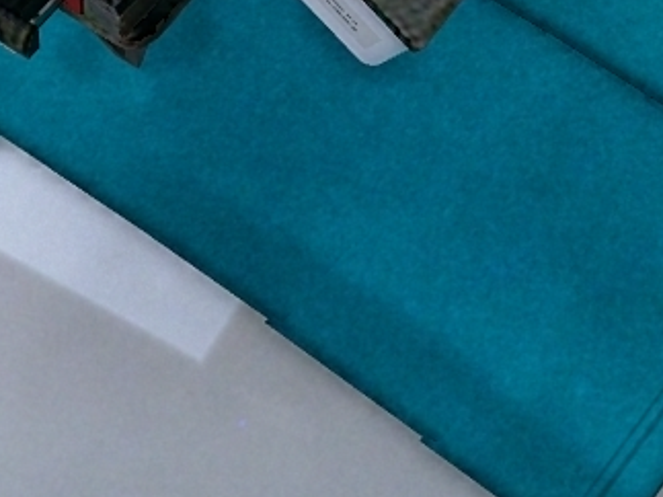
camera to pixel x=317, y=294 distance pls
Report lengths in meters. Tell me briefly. The depth of pixel x=317, y=294 is 0.638 m.
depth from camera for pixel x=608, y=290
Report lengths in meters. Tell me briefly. The z-distance from the camera to pixel x=608, y=290 is 0.651 m.
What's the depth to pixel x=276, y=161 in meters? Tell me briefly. Along the camera's viewing axis, pixel x=276, y=161 is 0.662 m out.
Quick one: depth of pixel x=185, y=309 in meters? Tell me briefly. Judging by eye, pixel x=185, y=309 is 0.635 m from the camera.
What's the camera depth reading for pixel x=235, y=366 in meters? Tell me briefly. The z-distance from the camera to pixel x=235, y=366 is 0.627 m.
